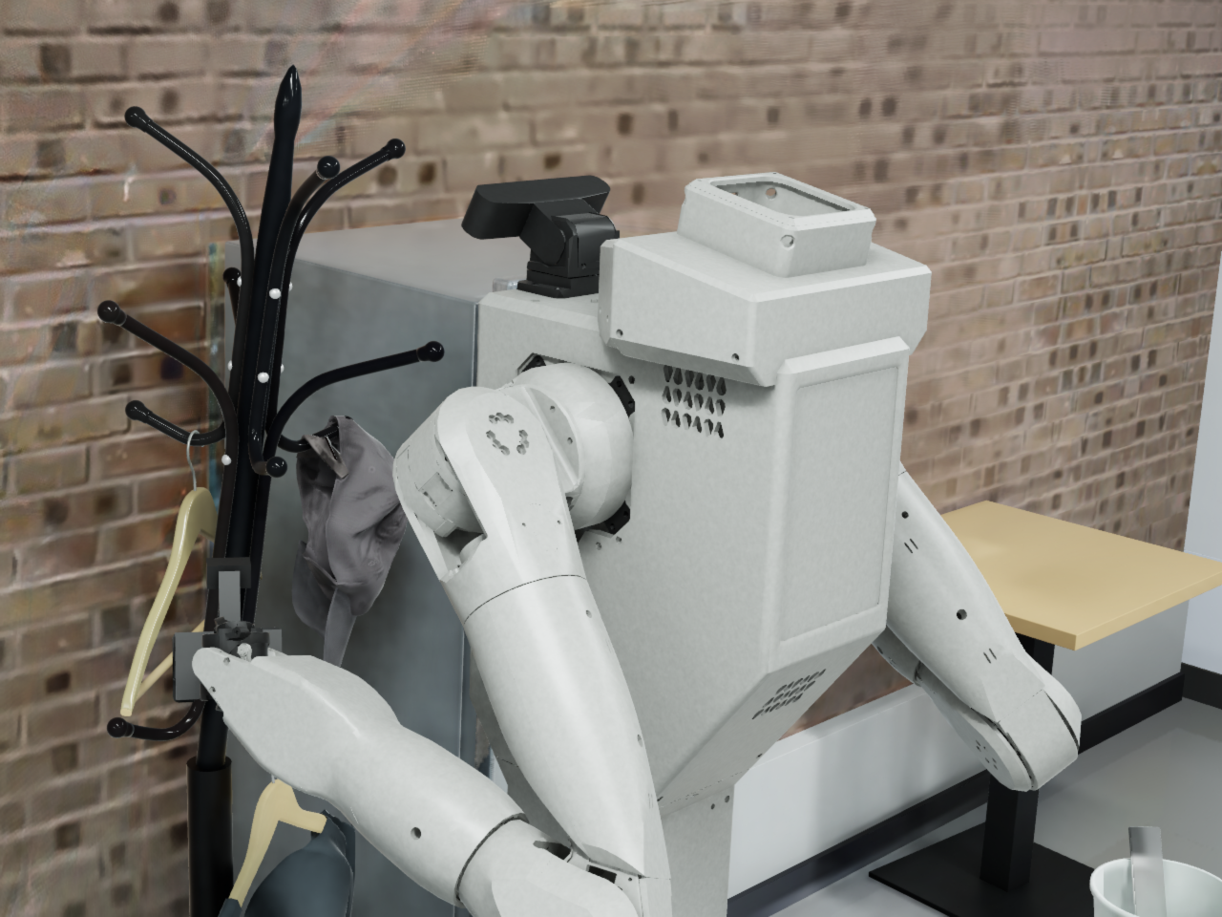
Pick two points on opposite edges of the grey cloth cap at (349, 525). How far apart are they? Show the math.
Physical span ≈ 26.8 cm
Edges: (346, 644), (353, 420)
Span in pixels = sqrt((353 - 346)^2 + (644 - 420)^2) = 224 px
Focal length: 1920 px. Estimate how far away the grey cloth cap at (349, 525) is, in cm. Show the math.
Distance = focal length * physical span / span in pixels = 1920 * 26.8 / 224 = 229.7 cm
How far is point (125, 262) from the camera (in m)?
2.56
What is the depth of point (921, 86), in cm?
380.0
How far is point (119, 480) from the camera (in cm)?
263.1
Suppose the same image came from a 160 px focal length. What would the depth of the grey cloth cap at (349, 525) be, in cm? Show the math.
Distance = focal length * physical span / span in pixels = 160 * 26.8 / 224 = 19.1 cm
